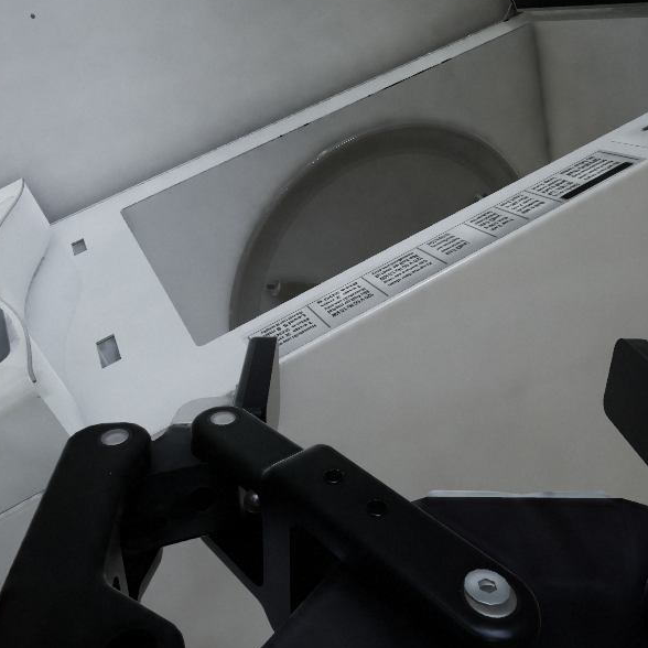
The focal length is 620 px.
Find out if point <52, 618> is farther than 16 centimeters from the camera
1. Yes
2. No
2.
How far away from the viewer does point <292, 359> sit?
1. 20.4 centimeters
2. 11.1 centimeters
1.
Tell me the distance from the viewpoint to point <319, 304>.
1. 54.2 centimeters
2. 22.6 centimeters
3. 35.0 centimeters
2.
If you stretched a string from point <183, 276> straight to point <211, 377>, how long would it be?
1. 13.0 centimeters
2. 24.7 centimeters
2.
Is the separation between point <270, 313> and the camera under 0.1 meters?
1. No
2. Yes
1.
